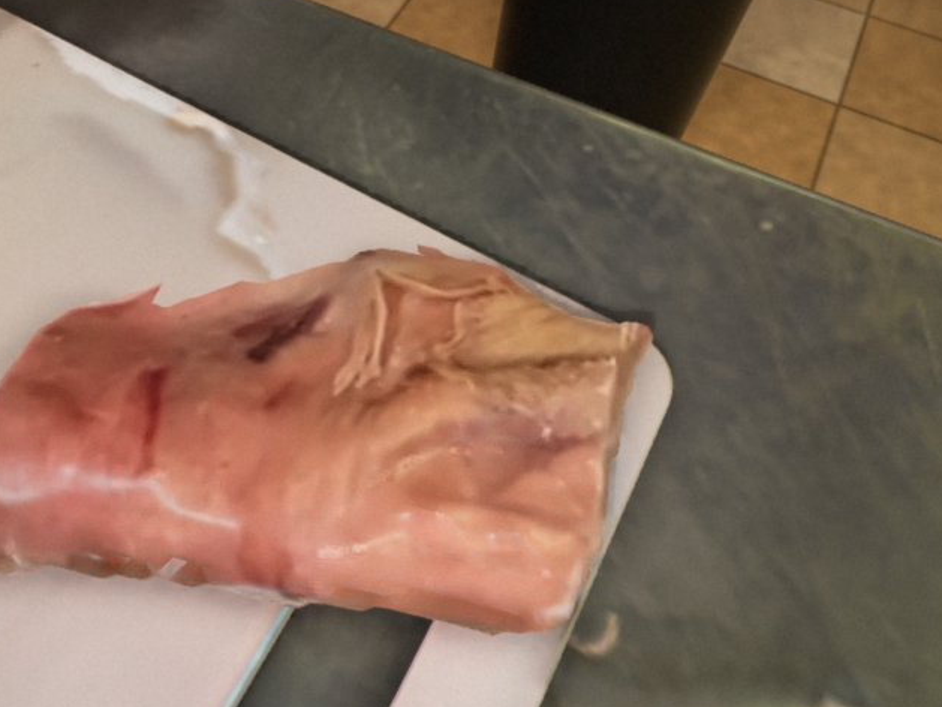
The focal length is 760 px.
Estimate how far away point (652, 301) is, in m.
0.234
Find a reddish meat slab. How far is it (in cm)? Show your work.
Pixel: (435, 439)
Opposite edges: (0, 382), (612, 460)
Apparent size = √((612 − 0)² + (460 − 382)²) = 617 px
Physical size ≈ 14.6 cm
Depth = focal length × physical size / apparent size = 760 × 14.6 / 617 = 18.0 cm
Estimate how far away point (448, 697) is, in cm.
17.0
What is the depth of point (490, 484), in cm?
17.7
